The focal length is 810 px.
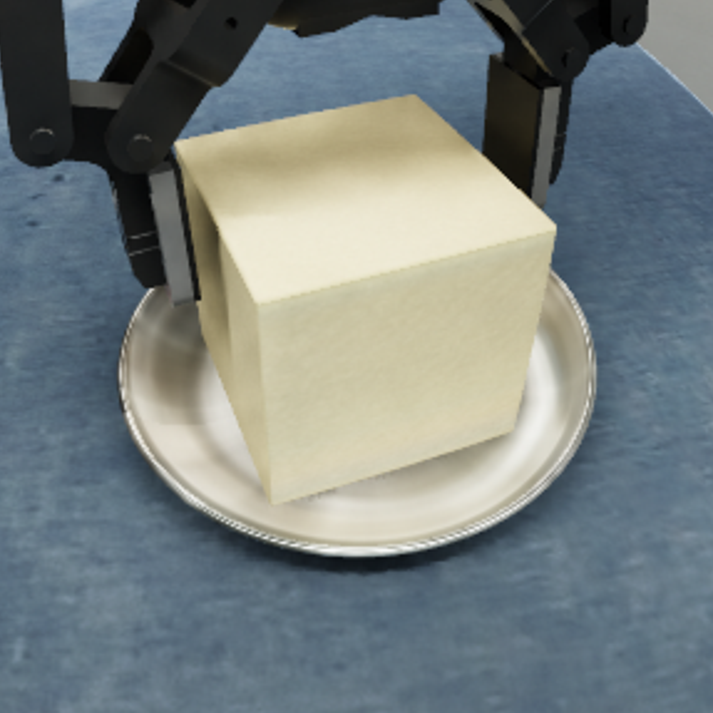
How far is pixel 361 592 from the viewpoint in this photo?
191mm

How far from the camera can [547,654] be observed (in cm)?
17.9

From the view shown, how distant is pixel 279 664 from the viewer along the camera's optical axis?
0.177m

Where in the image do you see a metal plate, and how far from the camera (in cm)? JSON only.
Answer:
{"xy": [195, 435], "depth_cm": 21.9}

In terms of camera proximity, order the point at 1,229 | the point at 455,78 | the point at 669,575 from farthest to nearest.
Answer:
the point at 455,78
the point at 1,229
the point at 669,575

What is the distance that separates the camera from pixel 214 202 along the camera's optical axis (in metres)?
0.179

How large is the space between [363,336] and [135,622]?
3.41 inches

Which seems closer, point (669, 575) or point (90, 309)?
point (669, 575)

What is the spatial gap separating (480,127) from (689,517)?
202 mm

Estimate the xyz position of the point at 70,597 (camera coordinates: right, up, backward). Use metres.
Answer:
(-0.068, -0.060, -0.186)

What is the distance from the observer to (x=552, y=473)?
198mm

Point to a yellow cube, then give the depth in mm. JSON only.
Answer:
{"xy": [388, 306], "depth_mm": 170}

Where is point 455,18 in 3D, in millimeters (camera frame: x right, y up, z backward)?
(62, 190, -436)

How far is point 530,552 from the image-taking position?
19.9 cm

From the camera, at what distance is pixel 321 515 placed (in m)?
0.203

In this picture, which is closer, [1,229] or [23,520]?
[23,520]

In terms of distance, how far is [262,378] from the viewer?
17.0cm

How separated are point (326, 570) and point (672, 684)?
89 millimetres

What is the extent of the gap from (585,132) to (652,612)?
225mm
